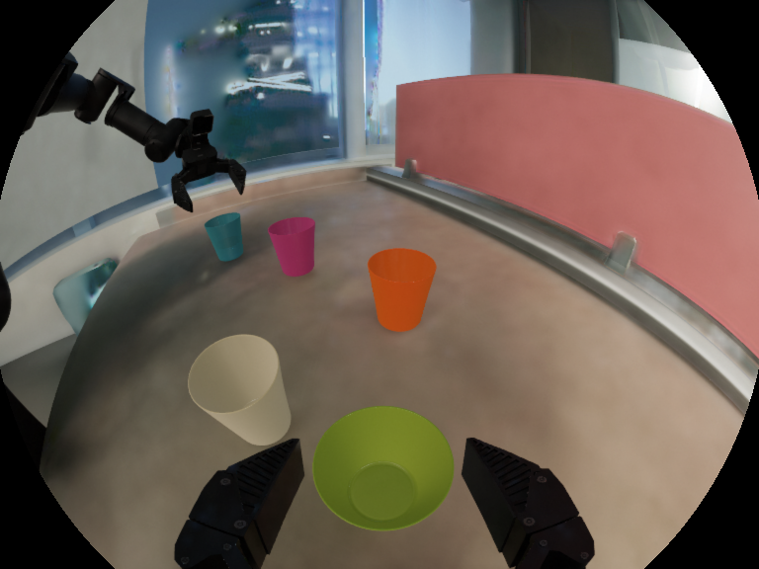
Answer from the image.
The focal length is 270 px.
**Which one is more distant from the lens: the orange plastic cup at x=392, y=290 or the pink plastic cup at x=297, y=262?**
The pink plastic cup.

**Which one is more distant from the lens: the teal plastic cup at x=225, y=240 or the green plastic cup at x=403, y=450?**
The teal plastic cup.

**Give me the direct distance from the orange plastic cup at x=392, y=290 to the teal plastic cup at x=225, y=240.**
~14.8 inches.

**What's the grasp width for the orange plastic cup at x=392, y=290?**
~2.7 inches.

